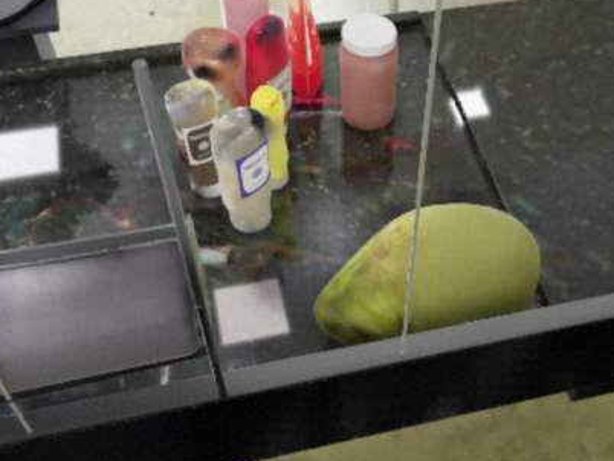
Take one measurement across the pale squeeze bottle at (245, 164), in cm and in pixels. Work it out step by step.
True size ≈ 6.0 cm
Opposite edges: (215, 167), (268, 162)
Apparent size = √((268 − 215)² + (167 − 162)²) = 53 px
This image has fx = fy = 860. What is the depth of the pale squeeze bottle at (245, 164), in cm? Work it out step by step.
Depth = focal length × true size / apparent size = 860 × 6.0 / 53 = 97.4 cm
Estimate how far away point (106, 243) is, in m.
0.663
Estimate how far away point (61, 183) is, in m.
1.041
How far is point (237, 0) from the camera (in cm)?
103.3
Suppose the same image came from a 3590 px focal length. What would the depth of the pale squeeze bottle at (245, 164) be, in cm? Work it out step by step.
Depth = focal length × true size / apparent size = 3590 × 6.0 / 53 = 406.4 cm
